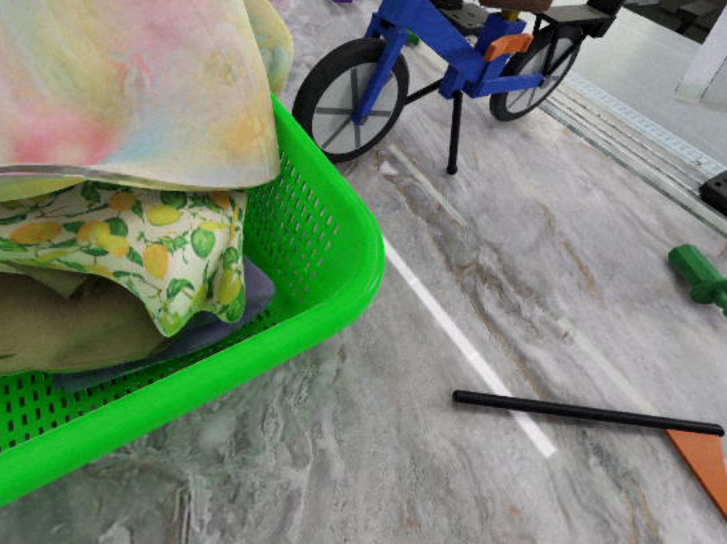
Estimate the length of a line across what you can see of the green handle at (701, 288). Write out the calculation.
Actual size ≈ 3.2 cm
Edges: (692, 299), (716, 270)
Size in the image = √((716 − 692)² + (299 − 270)²) = 38 px
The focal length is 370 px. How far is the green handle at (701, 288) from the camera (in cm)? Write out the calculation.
Depth = focal length × actual size ÷ size in the image = 370 × 3.2 ÷ 38 = 31.2 cm
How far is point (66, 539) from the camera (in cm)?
18.2
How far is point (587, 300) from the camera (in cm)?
32.2
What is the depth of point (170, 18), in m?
0.227
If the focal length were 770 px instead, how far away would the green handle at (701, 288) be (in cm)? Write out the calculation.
Depth = focal length × actual size ÷ size in the image = 770 × 3.2 ÷ 38 = 64.8 cm
